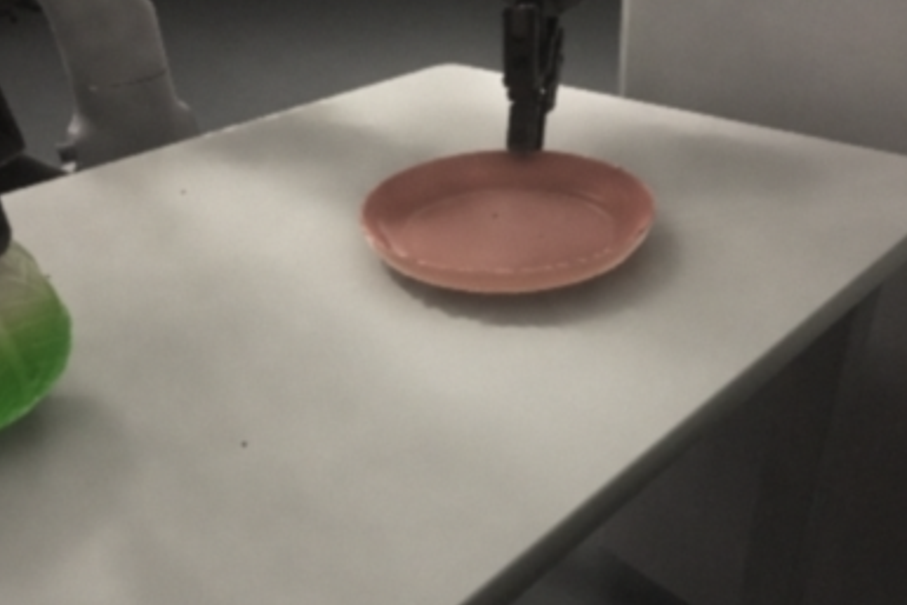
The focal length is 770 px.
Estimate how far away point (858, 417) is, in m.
0.809
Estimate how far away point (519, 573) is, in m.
0.310
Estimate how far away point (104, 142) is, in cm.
88.4
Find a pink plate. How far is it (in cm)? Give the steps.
Location: (531, 222)
Edges: (360, 220), (651, 220)
Size in the image = 651 - 360 = 291 px
True size ≈ 19.6 cm
Distance from the camera = focal length · true size / size in the image = 770 · 19.6 / 291 = 51.9 cm
